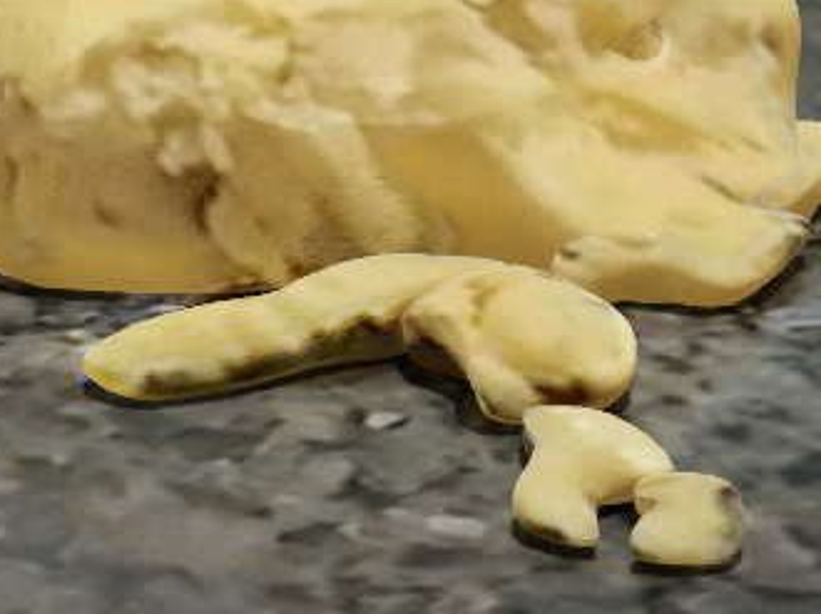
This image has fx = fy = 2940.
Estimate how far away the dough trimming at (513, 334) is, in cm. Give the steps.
Physical span ≈ 3.1 cm
Opposite edges: (446, 283), (607, 404)
Apparent span = √((607 - 446)² + (404 - 283)²) = 201 px
Distance = focal length · physical span / apparent span = 2940 · 3.1 / 201 = 45.3 cm
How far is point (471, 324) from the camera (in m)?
0.419
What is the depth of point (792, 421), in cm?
42.1
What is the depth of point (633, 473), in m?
0.395
